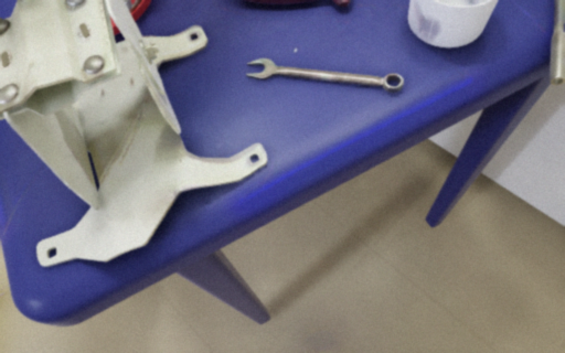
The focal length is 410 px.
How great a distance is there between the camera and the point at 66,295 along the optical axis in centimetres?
28.7

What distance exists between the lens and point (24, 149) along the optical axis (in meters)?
0.341

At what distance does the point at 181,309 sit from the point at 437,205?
2.083 ft

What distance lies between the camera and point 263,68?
0.353 metres

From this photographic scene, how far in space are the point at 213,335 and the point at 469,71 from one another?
2.681 ft

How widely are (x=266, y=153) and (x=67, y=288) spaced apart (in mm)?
170

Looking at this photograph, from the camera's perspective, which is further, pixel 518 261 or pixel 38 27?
pixel 518 261

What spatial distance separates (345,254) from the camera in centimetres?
99.1

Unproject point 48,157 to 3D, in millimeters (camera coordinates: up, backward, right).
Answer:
(12, -250, -142)

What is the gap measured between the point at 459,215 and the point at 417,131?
762mm

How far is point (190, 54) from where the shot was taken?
36.6 cm

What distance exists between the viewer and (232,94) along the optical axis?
344 mm

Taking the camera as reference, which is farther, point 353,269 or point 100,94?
point 353,269

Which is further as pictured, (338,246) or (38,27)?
(338,246)

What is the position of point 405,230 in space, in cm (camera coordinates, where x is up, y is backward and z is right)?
(-13.0, -100.2, 29.9)

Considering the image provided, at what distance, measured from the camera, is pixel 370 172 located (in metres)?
1.079

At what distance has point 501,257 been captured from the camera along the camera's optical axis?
0.950 m
